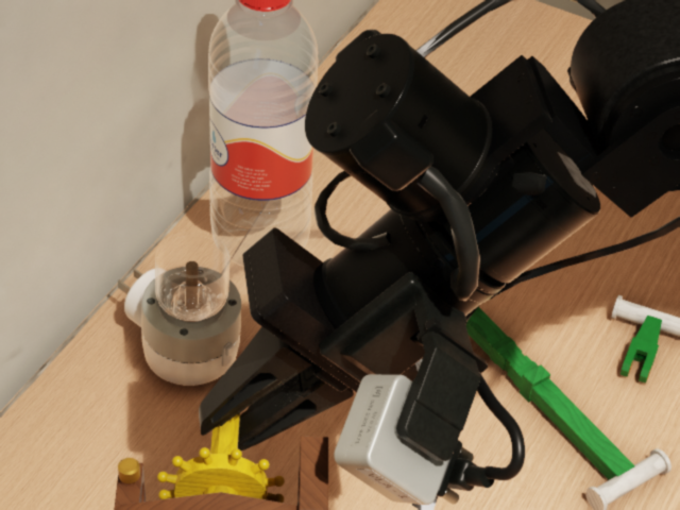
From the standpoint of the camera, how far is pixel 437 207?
0.652m

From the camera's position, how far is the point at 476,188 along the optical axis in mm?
653

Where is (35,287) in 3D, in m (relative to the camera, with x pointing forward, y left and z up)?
(0.902, 0.169, -0.018)

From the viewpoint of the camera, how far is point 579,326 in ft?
3.236

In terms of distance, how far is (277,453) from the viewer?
0.909 meters

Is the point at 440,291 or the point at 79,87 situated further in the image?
the point at 79,87

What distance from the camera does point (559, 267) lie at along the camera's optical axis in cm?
72.6

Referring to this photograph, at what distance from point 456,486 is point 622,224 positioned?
1.373 ft

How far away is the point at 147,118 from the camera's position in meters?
0.946

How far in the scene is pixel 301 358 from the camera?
722 millimetres

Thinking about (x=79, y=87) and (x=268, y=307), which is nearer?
(x=268, y=307)

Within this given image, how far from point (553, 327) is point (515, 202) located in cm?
32.8

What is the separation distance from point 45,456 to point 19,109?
203mm

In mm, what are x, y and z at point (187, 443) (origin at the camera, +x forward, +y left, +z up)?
(911, 85, -106)

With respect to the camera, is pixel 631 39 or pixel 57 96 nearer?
pixel 631 39

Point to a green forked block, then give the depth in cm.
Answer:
(649, 320), 97.5 cm

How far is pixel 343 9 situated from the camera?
3.799ft

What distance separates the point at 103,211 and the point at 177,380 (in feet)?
0.351
